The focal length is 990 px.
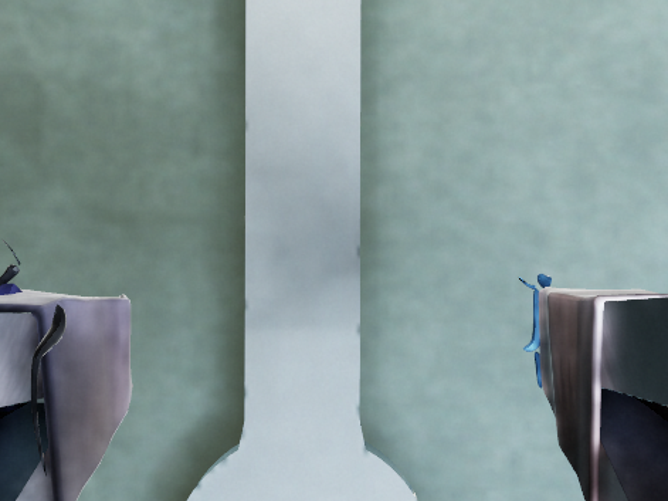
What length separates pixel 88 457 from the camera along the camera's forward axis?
0.118m

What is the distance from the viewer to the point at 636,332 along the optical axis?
0.094 meters

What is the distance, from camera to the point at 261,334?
0.162 metres

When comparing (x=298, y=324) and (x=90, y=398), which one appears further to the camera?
(x=298, y=324)

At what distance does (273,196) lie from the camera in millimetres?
163

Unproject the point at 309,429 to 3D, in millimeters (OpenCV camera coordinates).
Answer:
(-4, 29, 162)

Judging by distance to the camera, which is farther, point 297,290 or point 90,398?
point 297,290

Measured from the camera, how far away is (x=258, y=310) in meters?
0.163

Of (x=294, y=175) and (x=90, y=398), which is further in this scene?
(x=294, y=175)

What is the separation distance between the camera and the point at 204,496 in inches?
6.36

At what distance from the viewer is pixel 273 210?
0.163m

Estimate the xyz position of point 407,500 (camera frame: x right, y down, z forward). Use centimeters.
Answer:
(1.2, 4.1, 16.2)

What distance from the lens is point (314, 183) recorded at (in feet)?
0.536

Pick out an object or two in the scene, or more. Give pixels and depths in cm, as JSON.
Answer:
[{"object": "toy spanner", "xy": [305, 138], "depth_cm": 16.4}]

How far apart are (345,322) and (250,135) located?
3.5 centimetres

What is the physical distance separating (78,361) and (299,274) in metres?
0.054
